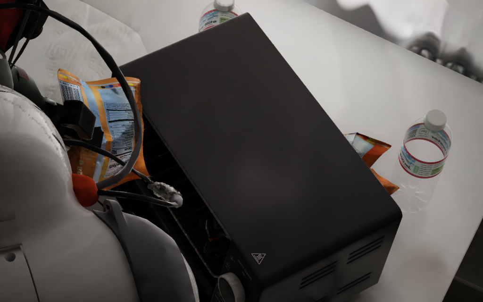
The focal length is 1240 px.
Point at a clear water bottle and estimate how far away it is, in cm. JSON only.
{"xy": [412, 183], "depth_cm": 165.4}
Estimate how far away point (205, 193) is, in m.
1.473
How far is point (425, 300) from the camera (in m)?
1.651
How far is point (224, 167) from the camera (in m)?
1.495
